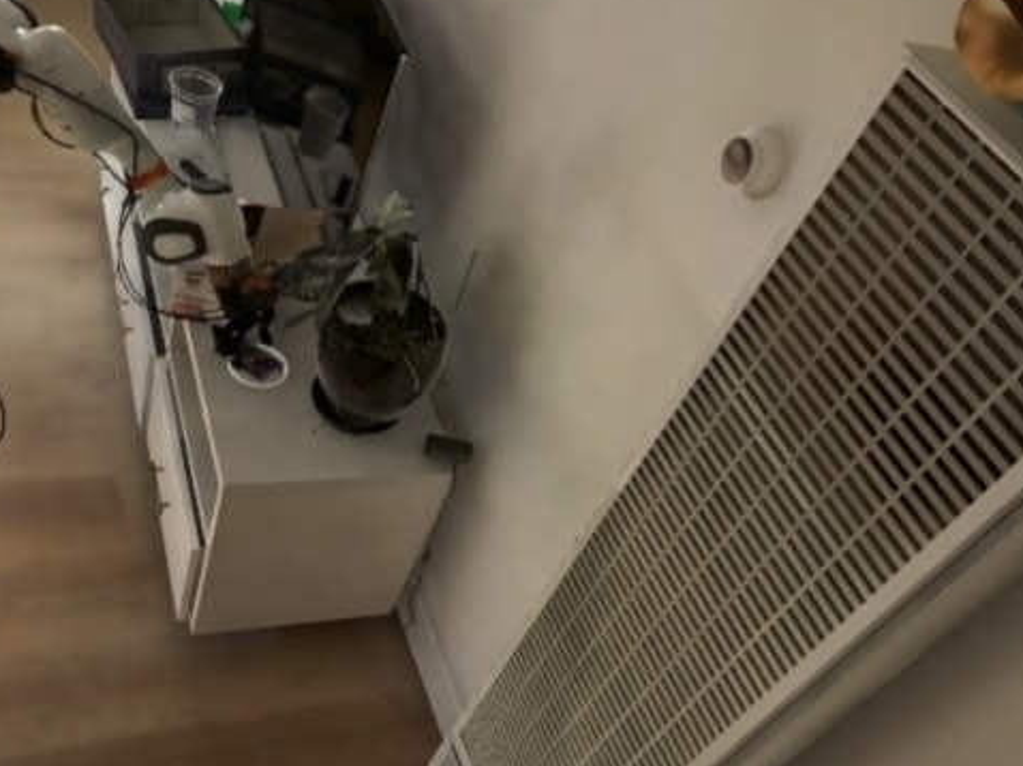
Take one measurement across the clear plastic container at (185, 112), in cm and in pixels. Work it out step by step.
Physical size: about 16.8 cm
Edges: (195, 69), (195, 145)
Size in pixels = 145 - 69 = 76 px
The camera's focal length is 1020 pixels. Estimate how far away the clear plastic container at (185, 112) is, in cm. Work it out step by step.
Distance from the camera = focal length * physical size / size in pixels = 1020 * 16.8 / 76 = 225.5 cm
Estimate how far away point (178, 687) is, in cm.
215.7
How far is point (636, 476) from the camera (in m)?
1.329
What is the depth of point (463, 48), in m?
1.940
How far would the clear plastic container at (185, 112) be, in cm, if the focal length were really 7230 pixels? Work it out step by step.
Distance from the camera = focal length * physical size / size in pixels = 7230 * 16.8 / 76 = 1598.2 cm
